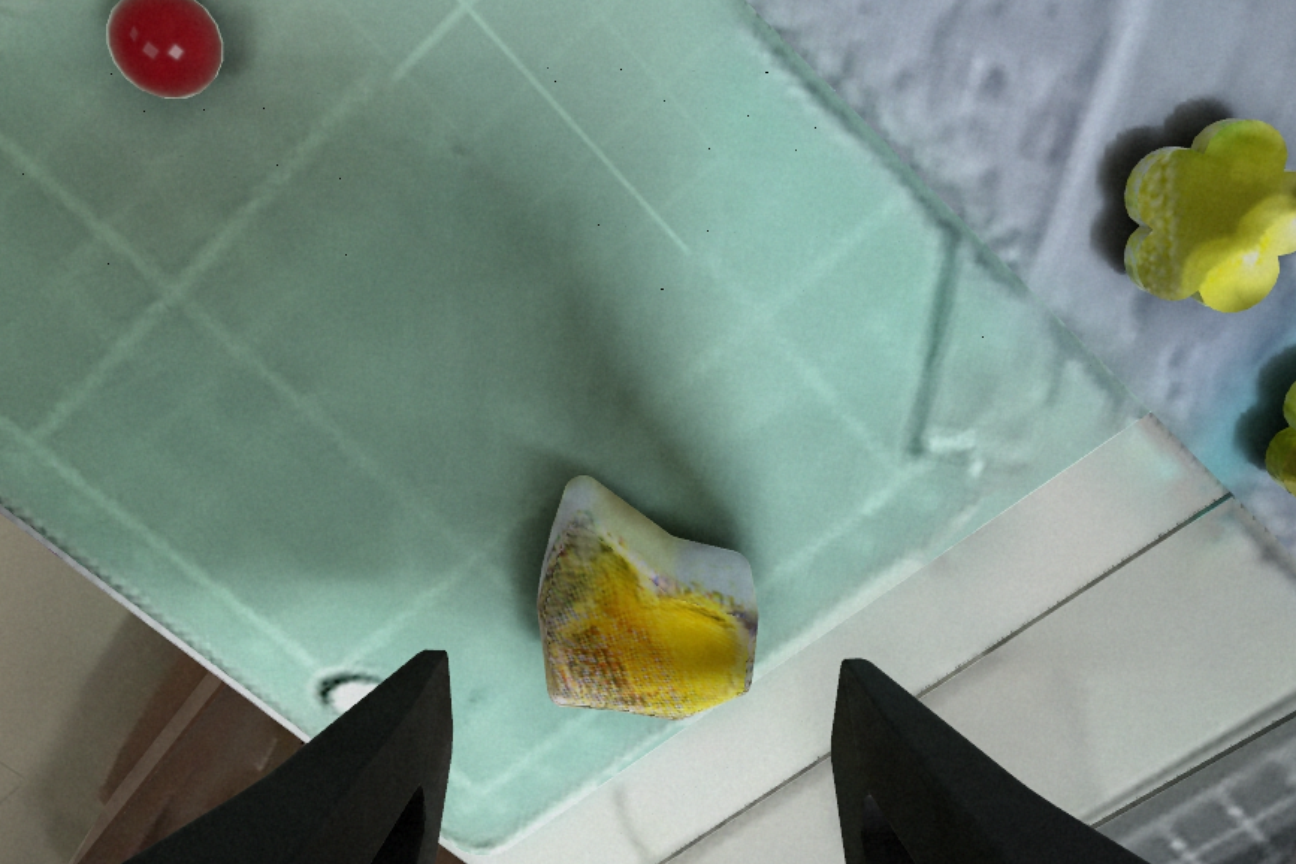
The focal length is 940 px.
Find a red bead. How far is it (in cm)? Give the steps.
Position in the image: (156, 62)
Opposite edges: (127, 79), (201, 5)
Apparent size = √((201 - 127)² + (79 - 5)²) = 105 px
Actual size ≈ 1.1 cm
Distance from the camera = focal length · actual size / apparent size = 940 · 1.1 / 105 = 9.8 cm
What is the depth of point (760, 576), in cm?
12.7
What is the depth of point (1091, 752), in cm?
14.1
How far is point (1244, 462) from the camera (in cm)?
11.9
